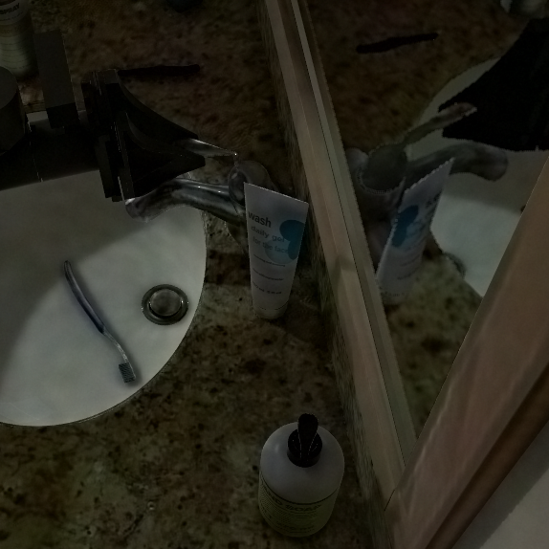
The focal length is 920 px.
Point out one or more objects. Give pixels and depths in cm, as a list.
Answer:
- sun spray (2, 19): 103.1 cm
- pump bottle (310, 451): 71.8 cm

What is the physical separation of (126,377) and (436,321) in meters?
0.539

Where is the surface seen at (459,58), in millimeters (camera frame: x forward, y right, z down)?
(509, 97, -114)

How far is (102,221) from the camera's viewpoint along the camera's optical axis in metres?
1.169

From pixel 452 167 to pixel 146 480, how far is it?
460 millimetres

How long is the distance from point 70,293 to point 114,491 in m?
0.342

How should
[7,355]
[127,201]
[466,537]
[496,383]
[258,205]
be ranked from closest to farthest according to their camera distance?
1. [496,383]
2. [466,537]
3. [258,205]
4. [127,201]
5. [7,355]

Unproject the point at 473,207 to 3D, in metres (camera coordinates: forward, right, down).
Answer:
(0.512, 0.105, -0.036)

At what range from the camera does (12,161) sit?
81.6cm

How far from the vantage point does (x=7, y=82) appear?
0.767m

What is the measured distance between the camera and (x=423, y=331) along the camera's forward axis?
63.7 centimetres

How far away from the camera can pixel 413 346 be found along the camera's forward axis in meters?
0.666

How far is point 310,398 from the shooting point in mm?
906

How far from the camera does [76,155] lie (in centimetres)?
82.7

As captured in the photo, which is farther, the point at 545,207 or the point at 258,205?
the point at 258,205

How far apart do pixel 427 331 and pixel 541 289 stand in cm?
23.3

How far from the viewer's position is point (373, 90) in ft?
2.286
